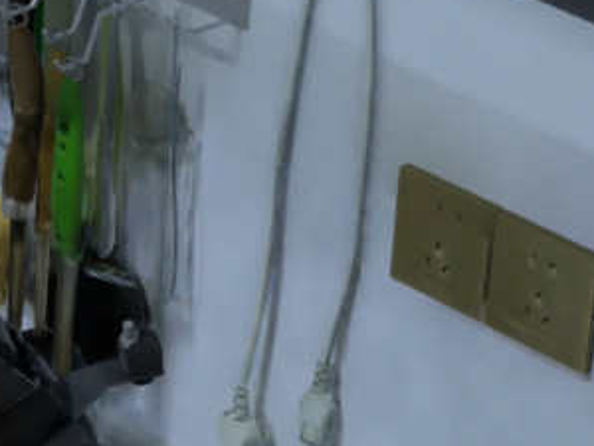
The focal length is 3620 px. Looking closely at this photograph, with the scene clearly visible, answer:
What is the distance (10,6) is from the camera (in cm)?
250.1

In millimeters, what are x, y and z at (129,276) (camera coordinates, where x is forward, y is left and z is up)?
(2648, 122, -39)

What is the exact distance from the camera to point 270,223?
253.5 centimetres

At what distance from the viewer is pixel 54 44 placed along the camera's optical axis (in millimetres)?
2504

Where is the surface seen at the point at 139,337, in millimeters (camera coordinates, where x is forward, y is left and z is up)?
(2414, 105, -77)

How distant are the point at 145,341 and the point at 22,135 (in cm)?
19.9

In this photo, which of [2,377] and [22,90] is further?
[22,90]

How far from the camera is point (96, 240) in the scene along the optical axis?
263.2 cm

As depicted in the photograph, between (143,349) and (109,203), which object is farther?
(109,203)

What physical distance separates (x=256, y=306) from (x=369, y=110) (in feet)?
0.658

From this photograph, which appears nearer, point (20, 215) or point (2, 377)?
point (2, 377)

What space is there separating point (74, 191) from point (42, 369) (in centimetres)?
17.1

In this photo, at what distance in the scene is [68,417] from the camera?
7.891ft

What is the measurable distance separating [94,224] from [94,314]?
3.95 inches

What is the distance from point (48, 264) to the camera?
2.583 metres

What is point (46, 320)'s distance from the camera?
271.5 centimetres

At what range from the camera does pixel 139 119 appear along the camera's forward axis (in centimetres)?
258.3

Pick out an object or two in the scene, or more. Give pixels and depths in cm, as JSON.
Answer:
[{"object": "white power cord", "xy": [292, 78], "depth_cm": 247.8}, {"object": "brown-handled utensil", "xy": [28, 139], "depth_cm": 252.2}]
